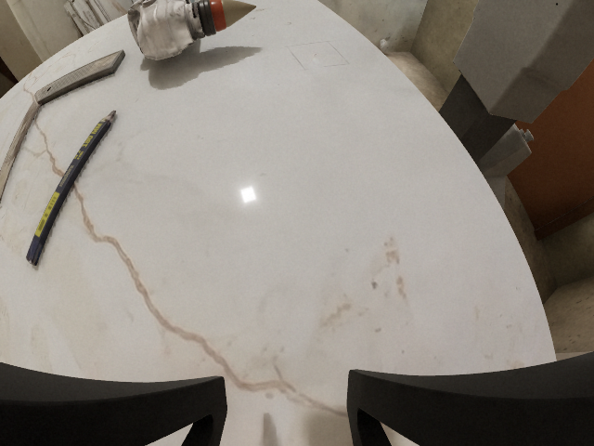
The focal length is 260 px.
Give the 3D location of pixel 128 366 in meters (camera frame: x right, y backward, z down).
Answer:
(-0.098, -0.109, 0.083)

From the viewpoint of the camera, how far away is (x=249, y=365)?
116 millimetres

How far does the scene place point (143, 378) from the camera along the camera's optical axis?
108 millimetres

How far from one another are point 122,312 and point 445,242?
0.20 m

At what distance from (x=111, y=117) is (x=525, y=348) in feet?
1.24

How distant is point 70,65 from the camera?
227mm

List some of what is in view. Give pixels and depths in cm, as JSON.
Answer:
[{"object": "metal try square", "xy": [68, 85], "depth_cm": 19.0}]

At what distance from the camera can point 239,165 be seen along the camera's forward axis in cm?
15.8

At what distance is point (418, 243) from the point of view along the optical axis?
143 mm

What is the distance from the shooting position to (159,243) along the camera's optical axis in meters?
0.14

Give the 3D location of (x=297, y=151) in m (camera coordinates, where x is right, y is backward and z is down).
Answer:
(0.000, -0.163, -0.047)

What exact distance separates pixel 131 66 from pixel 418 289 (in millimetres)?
341

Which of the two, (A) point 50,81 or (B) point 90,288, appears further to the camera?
(A) point 50,81

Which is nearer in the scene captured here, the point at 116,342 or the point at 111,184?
the point at 116,342

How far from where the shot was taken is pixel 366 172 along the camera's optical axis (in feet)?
0.52

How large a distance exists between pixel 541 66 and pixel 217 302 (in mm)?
508

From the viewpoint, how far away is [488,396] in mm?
16
